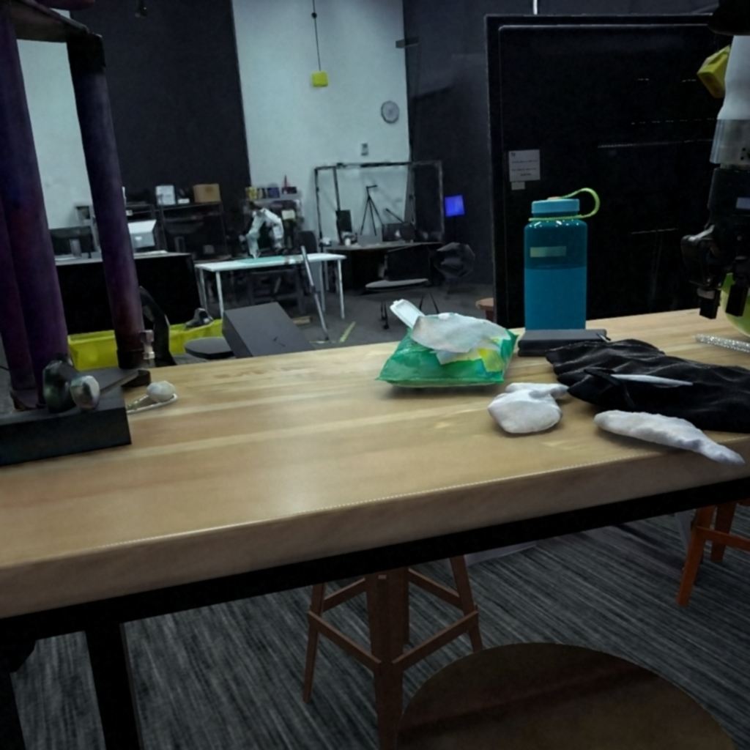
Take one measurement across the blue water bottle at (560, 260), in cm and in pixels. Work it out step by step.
True span ≈ 9.1 cm
Edges: (524, 256), (586, 263)
Span in the image = sqrt((586 - 524)^2 + (263 - 256)^2) = 62 px
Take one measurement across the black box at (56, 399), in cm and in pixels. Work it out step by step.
True span ≈ 8.8 cm
Edges: (50, 362), (66, 455)
Span in the image = sqrt((66 - 50)^2 + (455 - 362)^2) = 94 px
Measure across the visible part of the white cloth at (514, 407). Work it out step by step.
True span ≈ 6.8 cm
Edges: (487, 407), (559, 407)
Span in the image = 559 - 487 = 72 px
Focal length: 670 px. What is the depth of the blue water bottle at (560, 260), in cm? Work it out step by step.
Distance from the camera = focal length * true span / span in the image = 670 * 9.1 / 62 = 98.3 cm
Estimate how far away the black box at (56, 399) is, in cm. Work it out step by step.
Distance from the camera = focal length * true span / span in the image = 670 * 8.8 / 94 = 62.7 cm
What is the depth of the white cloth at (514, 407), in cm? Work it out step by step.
Distance from the camera = focal length * true span / span in the image = 670 * 6.8 / 72 = 63.3 cm
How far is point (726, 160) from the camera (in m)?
0.74
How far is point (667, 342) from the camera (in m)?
0.97
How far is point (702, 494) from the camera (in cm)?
61.8
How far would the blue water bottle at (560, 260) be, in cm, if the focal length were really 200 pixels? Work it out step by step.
Distance from the camera = focal length * true span / span in the image = 200 * 9.1 / 62 = 29.4 cm
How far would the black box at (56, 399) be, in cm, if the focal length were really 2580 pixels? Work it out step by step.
Distance from the camera = focal length * true span / span in the image = 2580 * 8.8 / 94 = 241.5 cm
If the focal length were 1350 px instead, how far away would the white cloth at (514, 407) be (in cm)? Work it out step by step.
Distance from the camera = focal length * true span / span in the image = 1350 * 6.8 / 72 = 127.5 cm
